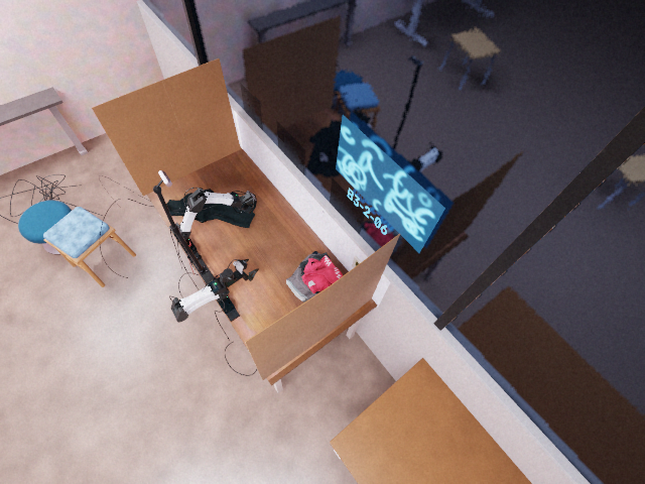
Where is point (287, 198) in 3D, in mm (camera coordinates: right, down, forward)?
(-254, -320, 2698)

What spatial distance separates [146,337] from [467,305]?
2.437m

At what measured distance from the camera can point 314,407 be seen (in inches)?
106.40

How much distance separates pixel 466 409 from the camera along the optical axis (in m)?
2.064

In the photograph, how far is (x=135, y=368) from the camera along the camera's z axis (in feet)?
9.100

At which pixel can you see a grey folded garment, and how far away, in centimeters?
[299,290], 232.6 centimeters

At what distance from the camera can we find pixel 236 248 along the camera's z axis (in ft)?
8.218

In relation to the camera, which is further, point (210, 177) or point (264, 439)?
point (210, 177)

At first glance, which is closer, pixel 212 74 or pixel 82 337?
pixel 212 74

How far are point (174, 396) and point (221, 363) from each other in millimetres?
384

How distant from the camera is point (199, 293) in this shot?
207.2 cm

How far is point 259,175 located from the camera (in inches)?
111.69

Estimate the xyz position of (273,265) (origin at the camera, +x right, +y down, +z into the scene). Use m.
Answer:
(-0.324, 0.157, 2.454)

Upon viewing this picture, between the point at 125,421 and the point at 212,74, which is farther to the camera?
the point at 125,421

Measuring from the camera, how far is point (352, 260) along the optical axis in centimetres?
231.9

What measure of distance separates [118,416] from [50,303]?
1.129 metres

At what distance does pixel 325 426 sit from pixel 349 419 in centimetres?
18.0

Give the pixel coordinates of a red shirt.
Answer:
(316, 279)

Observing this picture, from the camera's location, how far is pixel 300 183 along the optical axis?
2.350 metres
